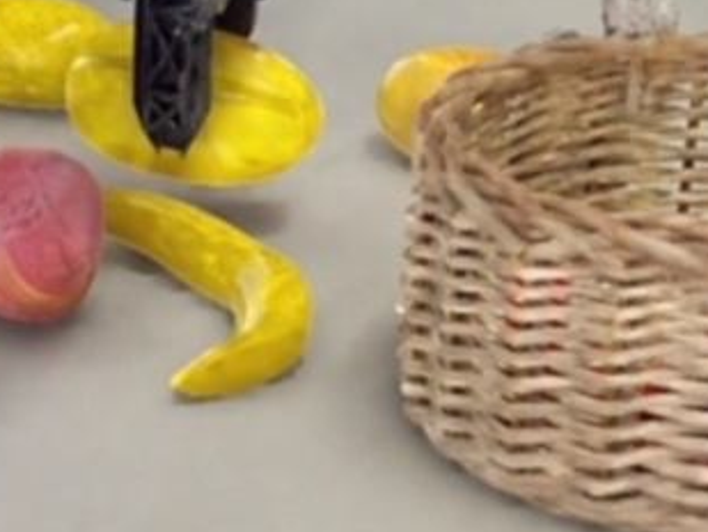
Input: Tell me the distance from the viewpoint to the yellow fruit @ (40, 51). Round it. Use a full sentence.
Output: The range from the camera to the yellow fruit @ (40, 51) is 1.6 meters.
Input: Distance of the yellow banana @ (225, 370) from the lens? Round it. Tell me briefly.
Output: The yellow banana @ (225, 370) sits 1.3 meters from the camera.
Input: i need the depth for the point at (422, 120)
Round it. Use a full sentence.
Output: The distance between the lens and the point at (422, 120) is 1.3 meters.
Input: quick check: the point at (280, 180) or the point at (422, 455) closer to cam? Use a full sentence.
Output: Of the point at (422, 455) and the point at (280, 180), the one nearer the lens is the point at (422, 455).
